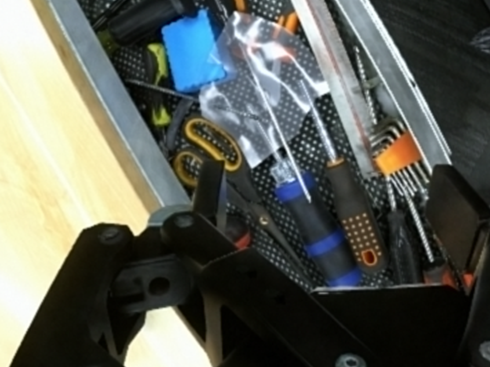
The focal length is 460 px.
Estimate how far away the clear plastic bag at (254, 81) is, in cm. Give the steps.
Physical span ≈ 9.8 cm
Edge pixels: (216, 41), (299, 128)
Span in pixels = √((299 − 216)² + (128 − 41)²) = 120 px
Depth = focal length × physical span ÷ span in pixels = 460 × 9.8 ÷ 120 = 37.6 cm
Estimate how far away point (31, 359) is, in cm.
6.8
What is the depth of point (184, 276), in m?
0.11
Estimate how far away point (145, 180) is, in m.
0.33
